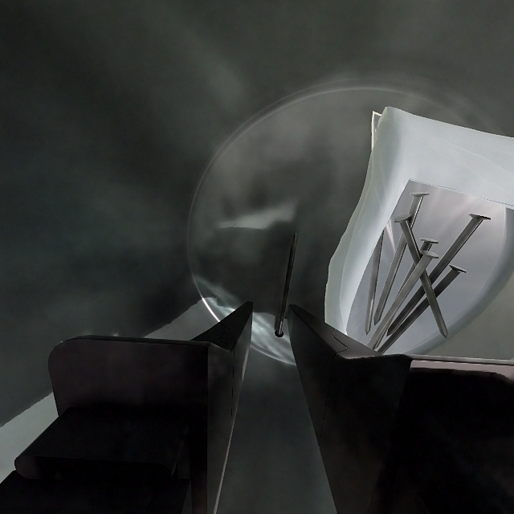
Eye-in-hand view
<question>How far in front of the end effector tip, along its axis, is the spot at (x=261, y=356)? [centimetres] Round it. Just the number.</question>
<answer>2</answer>
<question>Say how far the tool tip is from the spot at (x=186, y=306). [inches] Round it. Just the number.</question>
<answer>2</answer>
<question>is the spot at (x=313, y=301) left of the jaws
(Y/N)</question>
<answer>N</answer>
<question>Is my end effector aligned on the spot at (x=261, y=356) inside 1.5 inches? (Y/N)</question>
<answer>N</answer>
